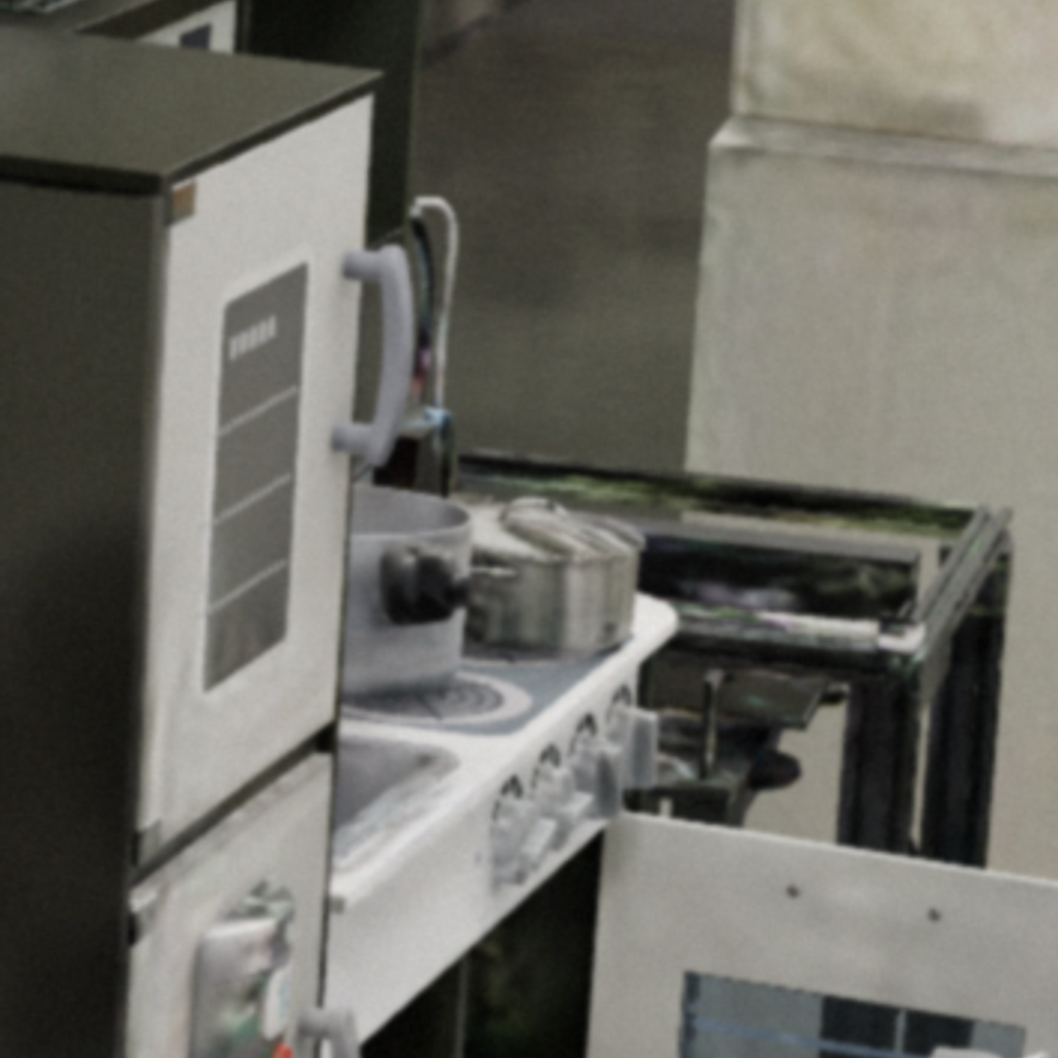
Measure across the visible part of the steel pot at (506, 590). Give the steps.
True span ≈ 5.0 cm
Opposite edges: (551, 559), (554, 653)
Span in the image = sqrt((554 - 551)^2 + (653 - 559)^2) = 94 px
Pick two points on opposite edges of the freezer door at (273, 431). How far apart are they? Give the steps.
True span ≈ 28.2 cm
Opposite edges: (269, 764), (278, 137)
Span in the image = sqrt((278 - 269)^2 + (764 - 137)^2) = 627 px
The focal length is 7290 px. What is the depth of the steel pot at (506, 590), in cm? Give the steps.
Distance from the camera = focal length * true span / span in the image = 7290 * 5.0 / 94 = 387.8 cm
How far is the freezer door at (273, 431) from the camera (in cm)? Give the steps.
Distance from the camera = focal length * true span / span in the image = 7290 * 28.2 / 627 = 327.9 cm
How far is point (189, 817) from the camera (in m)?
3.056
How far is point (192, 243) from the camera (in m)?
2.957
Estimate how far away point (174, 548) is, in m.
2.987
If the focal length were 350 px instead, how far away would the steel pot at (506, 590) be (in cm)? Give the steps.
Distance from the camera = focal length * true span / span in the image = 350 * 5.0 / 94 = 18.6 cm
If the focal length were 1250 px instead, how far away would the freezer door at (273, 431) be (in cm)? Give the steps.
Distance from the camera = focal length * true span / span in the image = 1250 * 28.2 / 627 = 56.2 cm
